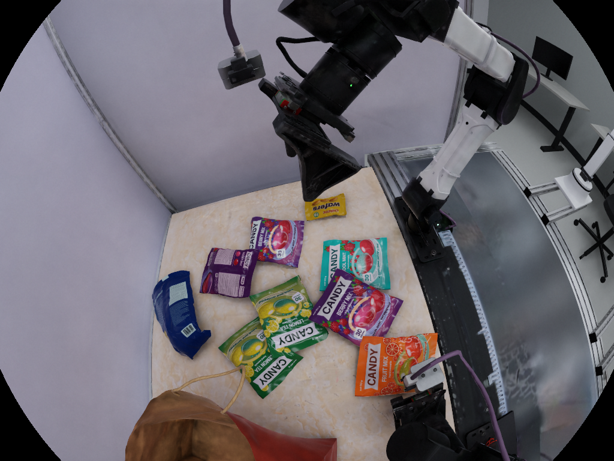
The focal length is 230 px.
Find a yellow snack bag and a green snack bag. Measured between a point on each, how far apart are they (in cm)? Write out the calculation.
Yellow snack bag: at (319, 209), depth: about 62.1 cm
Green snack bag: at (283, 329), depth: about 45.2 cm
Offset in the image plane: about 27.5 cm
Depth offset = 62.1 - 45.2 = 16.9 cm
Distance = sqrt(offset in the image plane^2 + depth offset^2) = sqrt(27.5^2 + 16.9^2) = 32.3 cm
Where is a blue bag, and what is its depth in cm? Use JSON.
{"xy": [174, 296], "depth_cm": 50.3}
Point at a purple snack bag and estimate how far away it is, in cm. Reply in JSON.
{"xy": [360, 300], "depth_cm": 44.9}
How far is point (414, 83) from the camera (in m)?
0.519
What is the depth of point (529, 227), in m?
0.471
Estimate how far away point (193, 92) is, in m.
0.475
